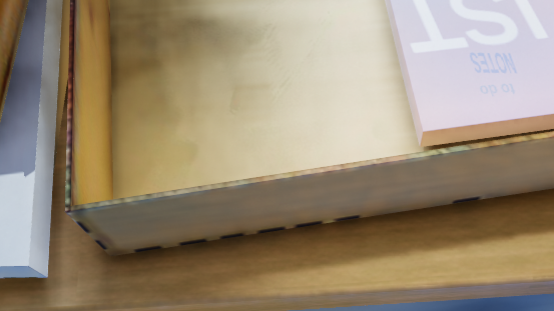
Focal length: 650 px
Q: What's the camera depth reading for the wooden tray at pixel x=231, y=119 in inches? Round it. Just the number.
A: 18
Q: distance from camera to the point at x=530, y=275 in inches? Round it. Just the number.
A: 15
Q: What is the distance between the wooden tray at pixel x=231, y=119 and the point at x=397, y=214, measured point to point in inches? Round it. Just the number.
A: 5
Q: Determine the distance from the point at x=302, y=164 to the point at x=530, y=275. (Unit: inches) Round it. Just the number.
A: 6
